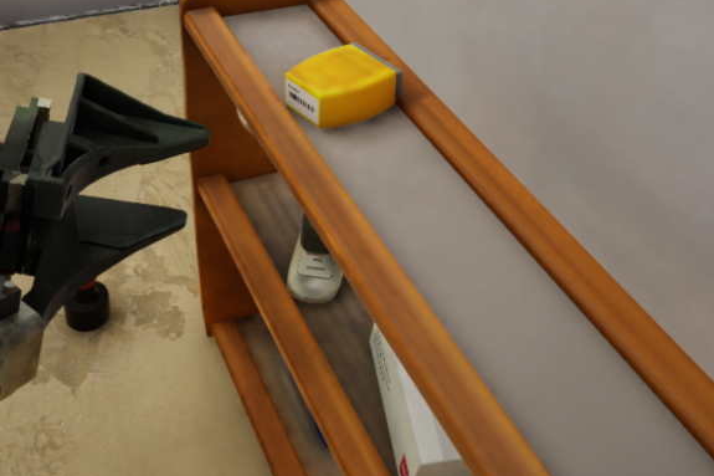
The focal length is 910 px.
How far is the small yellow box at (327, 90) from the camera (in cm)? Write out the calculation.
Physical size: about 6.5 cm
Opposite edges: (285, 103), (399, 69)
Size in pixels = sqrt((399 - 285)^2 + (103 - 69)^2) = 119 px
Depth = focal length * physical size / size in pixels = 910 * 6.5 / 119 = 49.7 cm
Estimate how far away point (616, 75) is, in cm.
52.2
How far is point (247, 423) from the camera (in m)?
0.67
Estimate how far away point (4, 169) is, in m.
0.42
